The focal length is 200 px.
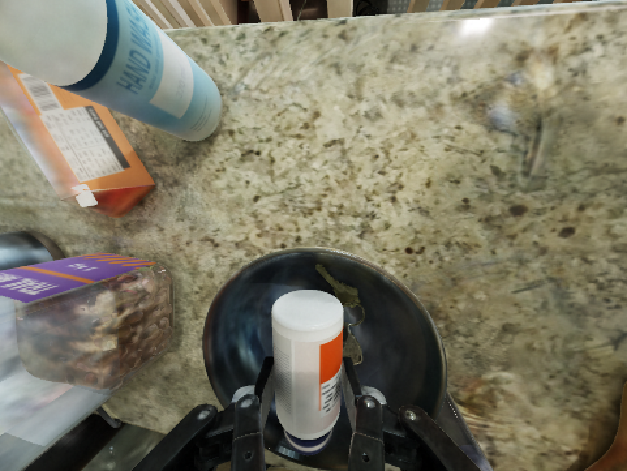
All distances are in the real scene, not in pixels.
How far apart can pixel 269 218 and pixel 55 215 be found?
288 mm

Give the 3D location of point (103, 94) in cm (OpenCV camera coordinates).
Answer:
(-12.7, -8.6, 11.7)

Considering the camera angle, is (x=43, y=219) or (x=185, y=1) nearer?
(x=43, y=219)

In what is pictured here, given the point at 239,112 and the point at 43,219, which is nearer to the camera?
the point at 239,112

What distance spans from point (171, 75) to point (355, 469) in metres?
0.233

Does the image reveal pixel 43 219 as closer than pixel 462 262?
No

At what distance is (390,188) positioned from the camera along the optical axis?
0.184 m

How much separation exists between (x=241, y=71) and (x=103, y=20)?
0.111m

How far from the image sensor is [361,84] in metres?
0.175

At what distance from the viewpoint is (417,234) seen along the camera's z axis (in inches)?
7.36

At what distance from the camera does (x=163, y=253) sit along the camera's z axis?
23.1cm

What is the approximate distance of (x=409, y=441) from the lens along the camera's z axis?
0.089 meters

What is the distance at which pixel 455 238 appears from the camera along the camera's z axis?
18.3 centimetres

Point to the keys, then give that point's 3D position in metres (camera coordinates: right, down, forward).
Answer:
(343,296), at (0.029, 0.059, 0.192)

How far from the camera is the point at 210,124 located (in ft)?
0.616

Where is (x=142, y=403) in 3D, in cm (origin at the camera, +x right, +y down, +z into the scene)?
(-23.8, 23.4, 27.2)

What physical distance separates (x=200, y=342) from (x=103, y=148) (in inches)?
9.47

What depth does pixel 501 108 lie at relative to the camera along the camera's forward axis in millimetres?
163
